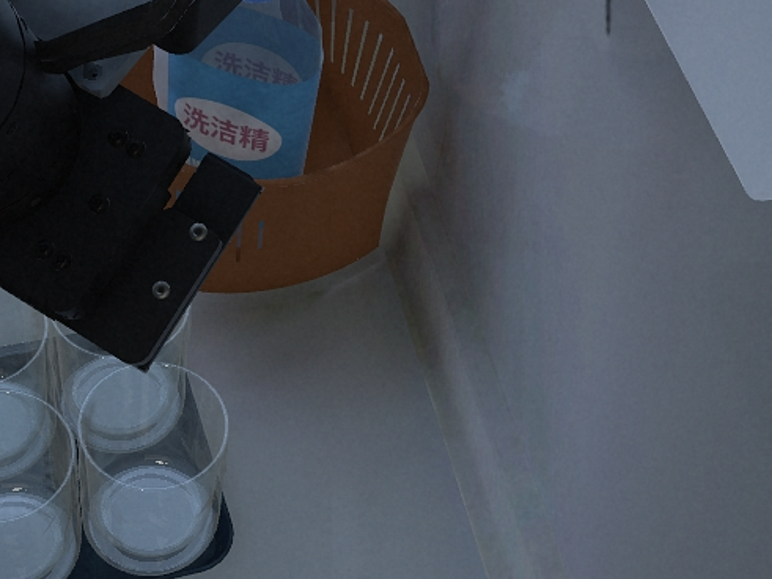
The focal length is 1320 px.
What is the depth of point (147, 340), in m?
0.387
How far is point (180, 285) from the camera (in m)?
0.389
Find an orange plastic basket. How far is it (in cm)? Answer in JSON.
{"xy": [323, 213], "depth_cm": 71.4}
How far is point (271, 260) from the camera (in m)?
0.732
